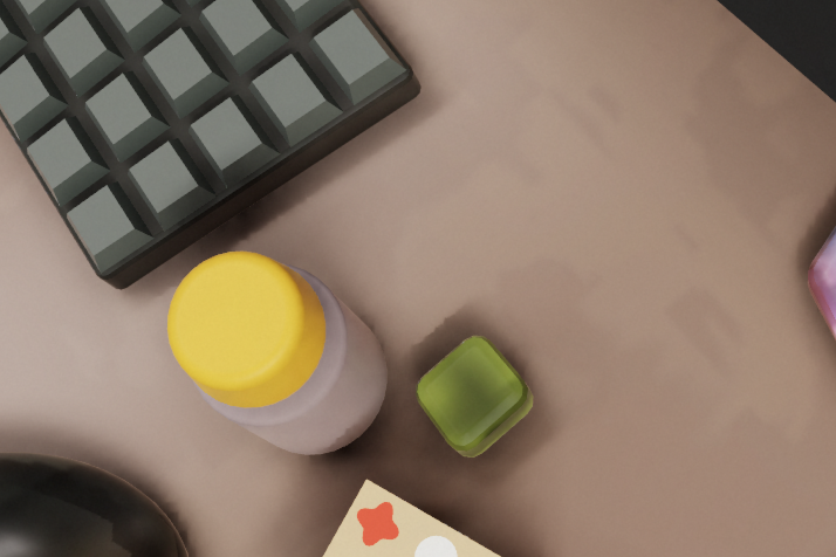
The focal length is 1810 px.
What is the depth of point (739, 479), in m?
0.43
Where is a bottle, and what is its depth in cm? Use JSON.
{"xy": [257, 360], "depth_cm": 38.2}
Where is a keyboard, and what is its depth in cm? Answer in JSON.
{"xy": [221, 5], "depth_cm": 47.0}
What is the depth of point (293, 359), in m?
0.39
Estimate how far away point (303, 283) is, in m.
0.40
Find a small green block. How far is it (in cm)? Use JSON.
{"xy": [452, 400], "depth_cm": 43.2}
